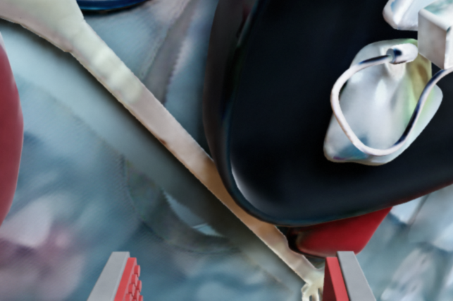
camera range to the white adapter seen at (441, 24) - 25.7cm
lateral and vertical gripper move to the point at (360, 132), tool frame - 7.1cm to the right, then 2.0cm down
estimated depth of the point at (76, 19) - 23.5cm
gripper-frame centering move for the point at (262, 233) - 1.8cm to the right, then 12.6cm down
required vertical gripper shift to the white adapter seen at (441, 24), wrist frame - 4.6cm up
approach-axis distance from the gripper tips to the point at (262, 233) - 21.8cm
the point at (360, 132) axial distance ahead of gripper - 16.3cm
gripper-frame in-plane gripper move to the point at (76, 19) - 7.1cm to the left, then 5.3cm up
